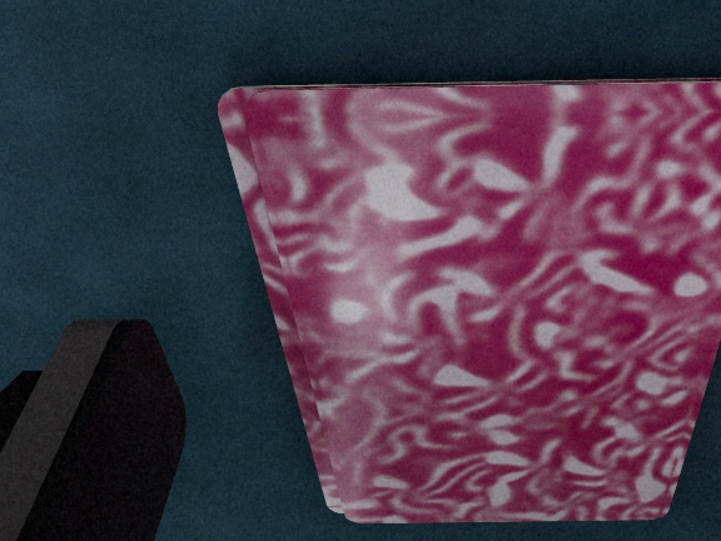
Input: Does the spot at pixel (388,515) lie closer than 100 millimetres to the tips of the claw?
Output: yep
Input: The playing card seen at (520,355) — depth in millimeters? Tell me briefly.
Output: 107 millimetres from the camera.
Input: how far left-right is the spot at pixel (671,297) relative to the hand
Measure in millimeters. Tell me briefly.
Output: 18 millimetres to the right or so.
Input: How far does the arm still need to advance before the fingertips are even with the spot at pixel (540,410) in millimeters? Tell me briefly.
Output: That'd be 6 millimetres.
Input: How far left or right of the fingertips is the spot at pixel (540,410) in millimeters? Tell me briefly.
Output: 3 millimetres to the right to line up with the spot at pixel (540,410).
